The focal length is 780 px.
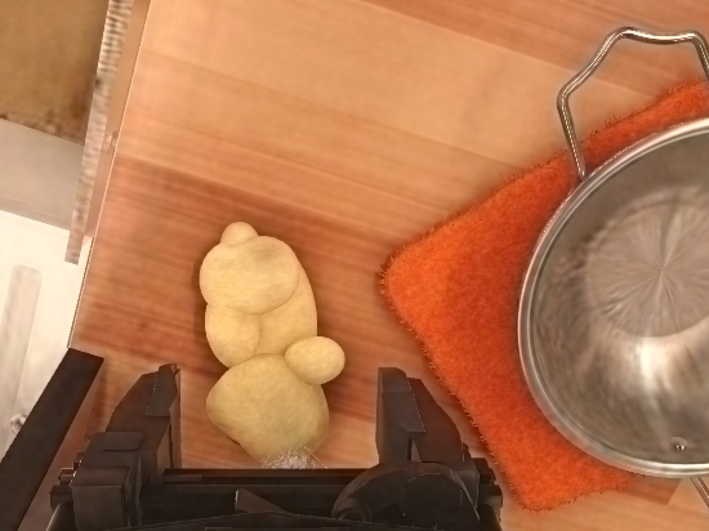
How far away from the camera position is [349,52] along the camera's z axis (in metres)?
0.206

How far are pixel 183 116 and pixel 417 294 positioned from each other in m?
0.082

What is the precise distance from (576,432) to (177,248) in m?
0.120

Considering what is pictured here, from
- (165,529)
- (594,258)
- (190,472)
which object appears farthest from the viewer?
(594,258)

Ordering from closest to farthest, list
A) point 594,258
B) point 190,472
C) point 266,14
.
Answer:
point 190,472 → point 266,14 → point 594,258

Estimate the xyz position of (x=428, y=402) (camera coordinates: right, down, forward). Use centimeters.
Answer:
(1.8, 3.3, 19.1)

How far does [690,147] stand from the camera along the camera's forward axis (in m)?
0.204

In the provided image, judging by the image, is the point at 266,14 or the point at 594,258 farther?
the point at 594,258

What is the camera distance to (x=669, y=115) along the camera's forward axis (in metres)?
0.212

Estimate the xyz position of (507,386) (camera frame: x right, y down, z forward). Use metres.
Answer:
(0.045, 0.036, 0.234)

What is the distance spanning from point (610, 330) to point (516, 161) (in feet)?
0.187

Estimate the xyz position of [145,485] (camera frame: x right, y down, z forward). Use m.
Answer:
(-0.045, 0.047, 0.165)

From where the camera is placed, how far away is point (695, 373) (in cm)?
23.2

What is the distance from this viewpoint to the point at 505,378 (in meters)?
0.233

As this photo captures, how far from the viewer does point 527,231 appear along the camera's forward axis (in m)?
0.218

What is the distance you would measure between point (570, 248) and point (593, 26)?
59 millimetres

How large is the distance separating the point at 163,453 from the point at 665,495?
17.1 centimetres

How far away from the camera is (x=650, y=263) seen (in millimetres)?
225

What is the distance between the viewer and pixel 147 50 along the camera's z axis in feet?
0.664

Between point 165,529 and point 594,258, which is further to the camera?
point 594,258

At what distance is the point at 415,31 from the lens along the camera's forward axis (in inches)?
8.10

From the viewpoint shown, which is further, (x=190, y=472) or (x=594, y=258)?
(x=594, y=258)

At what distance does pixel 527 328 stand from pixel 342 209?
0.199ft
